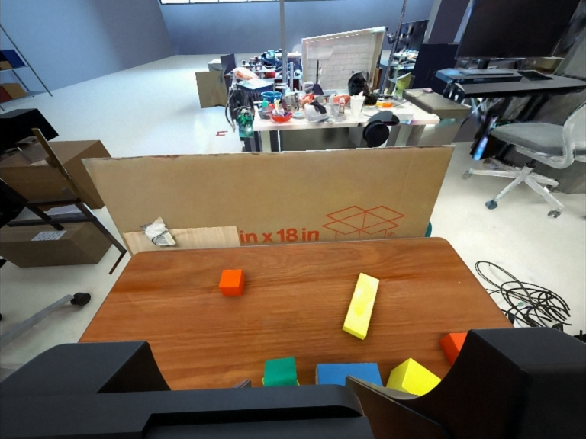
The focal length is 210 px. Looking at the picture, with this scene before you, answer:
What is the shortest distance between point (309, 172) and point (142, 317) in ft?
1.101

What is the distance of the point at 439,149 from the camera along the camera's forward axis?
334 mm

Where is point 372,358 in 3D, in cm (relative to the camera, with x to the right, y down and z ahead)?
(10.0, 17.4, 25.7)

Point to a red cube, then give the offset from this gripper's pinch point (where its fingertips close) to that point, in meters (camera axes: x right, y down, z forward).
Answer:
(229, 286), offset (-0.096, -0.005, 0.172)

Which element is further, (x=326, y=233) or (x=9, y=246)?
(x=9, y=246)

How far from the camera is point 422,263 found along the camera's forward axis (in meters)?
0.356

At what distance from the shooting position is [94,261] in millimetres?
1242

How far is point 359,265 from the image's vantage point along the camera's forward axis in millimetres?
355

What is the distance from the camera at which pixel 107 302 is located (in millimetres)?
316

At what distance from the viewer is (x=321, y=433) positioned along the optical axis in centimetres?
2.6

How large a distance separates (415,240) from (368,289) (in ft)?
0.534

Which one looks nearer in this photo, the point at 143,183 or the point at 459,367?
the point at 459,367

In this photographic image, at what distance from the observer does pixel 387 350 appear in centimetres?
26.3

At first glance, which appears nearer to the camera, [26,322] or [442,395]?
[442,395]

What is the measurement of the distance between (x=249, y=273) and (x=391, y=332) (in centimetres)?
22.8

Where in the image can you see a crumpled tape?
[157,236]

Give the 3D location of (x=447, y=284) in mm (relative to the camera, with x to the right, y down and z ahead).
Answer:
(245, 104, 326)

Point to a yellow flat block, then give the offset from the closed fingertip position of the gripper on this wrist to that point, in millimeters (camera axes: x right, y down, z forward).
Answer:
(363, 284), offset (104, -3, 186)

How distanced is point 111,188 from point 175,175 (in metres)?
0.115

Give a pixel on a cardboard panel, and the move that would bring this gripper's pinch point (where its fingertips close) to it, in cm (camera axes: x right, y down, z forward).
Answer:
(162, 188), offset (-22.9, -15.5, 22.7)

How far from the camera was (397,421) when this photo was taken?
0.070 meters
